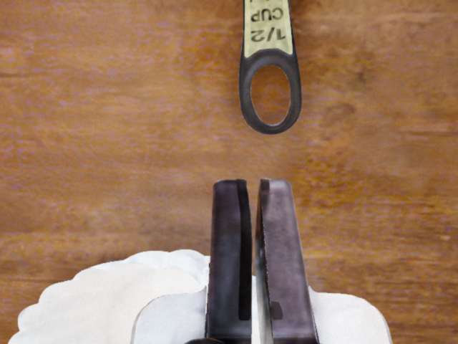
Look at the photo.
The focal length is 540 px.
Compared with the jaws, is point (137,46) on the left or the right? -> left
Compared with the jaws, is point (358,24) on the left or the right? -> right
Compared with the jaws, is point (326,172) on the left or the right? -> right
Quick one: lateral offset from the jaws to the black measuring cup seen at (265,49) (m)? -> right by 0.008
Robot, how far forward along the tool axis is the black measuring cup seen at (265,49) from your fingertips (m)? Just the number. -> 0.090
